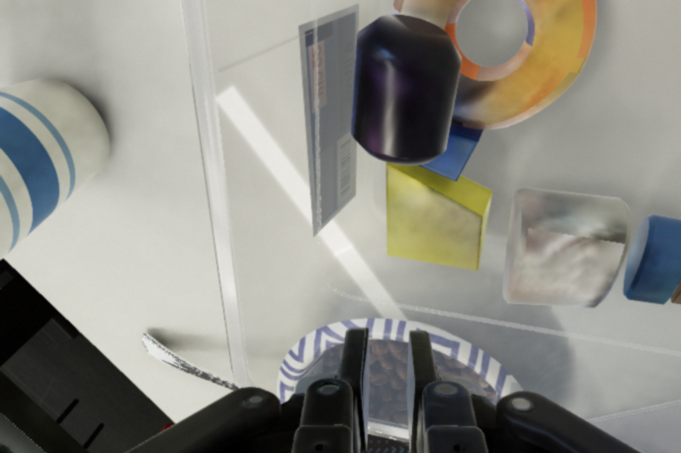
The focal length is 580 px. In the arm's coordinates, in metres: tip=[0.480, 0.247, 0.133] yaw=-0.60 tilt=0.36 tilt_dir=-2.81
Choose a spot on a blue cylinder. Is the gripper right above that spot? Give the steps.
Blue cylinder: pixel (654, 258)
Where the gripper would land: (427, 220)
Error right in the picture ≈ 0.098 m
Error up in the picture ≈ -0.003 m
Picture right, in the arm's axes = (cos(yaw), sin(yaw)) = (cos(-0.60), sin(-0.60)) = (0.825, -0.565)
Picture up, in the arm's axes = (-sin(yaw), cos(yaw)) = (0.565, 0.825)
Move = error right × picture right + error up × picture up = 0.098 × (0.825, -0.565) + (-0.003) × (0.565, 0.825) = (0.079, -0.058) m
Target = tip + move = (0.480, 0.247) + (0.079, -0.058) = (0.559, 0.189) m
Length of the move = √(0.079² + (-0.058)²) = 0.098 m
Lined up (within 0.02 m)? 0.098 ≥ 0.02, so no
